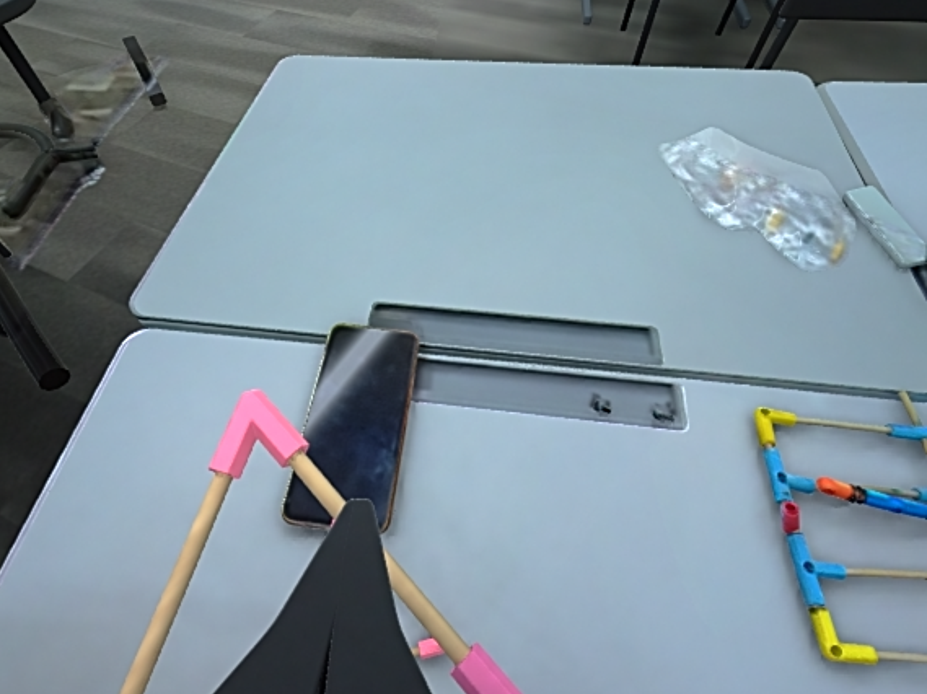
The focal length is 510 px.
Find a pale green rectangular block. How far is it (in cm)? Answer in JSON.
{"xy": [916, 250], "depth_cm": 45.4}
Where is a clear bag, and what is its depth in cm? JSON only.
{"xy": [761, 189], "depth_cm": 50.4}
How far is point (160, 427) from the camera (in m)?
0.399
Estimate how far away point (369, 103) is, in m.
0.637
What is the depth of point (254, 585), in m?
0.332
